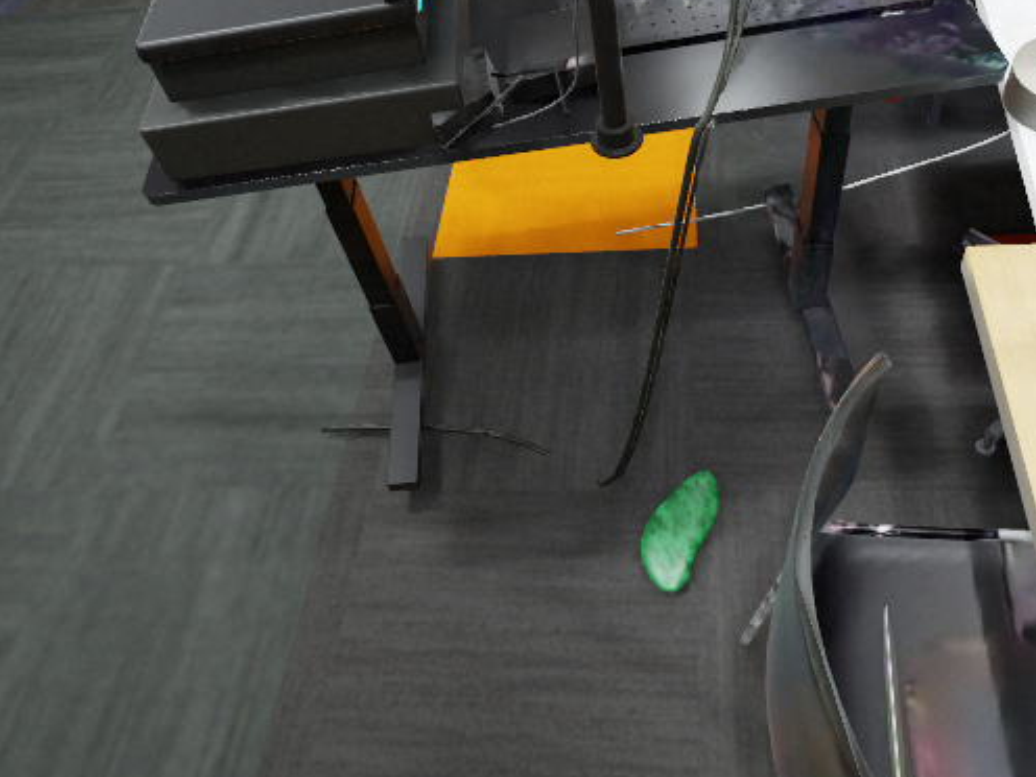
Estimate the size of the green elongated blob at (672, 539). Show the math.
Real size ~ 22.3 cm
Endpoints: (653, 582), (703, 472)
Size in pixels = sqrt((703 - 653)**2 + (582 - 472)**2) = 121 px
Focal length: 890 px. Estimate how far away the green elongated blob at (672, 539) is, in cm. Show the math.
Depth = focal length * real size / size in pixels = 890 * 22.3 / 121 = 164.0 cm
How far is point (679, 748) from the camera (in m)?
1.345
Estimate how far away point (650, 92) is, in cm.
104.8
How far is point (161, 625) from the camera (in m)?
1.572
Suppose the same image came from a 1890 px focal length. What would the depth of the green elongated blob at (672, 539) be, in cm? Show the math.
Depth = focal length * real size / size in pixels = 1890 * 22.3 / 121 = 348.3 cm
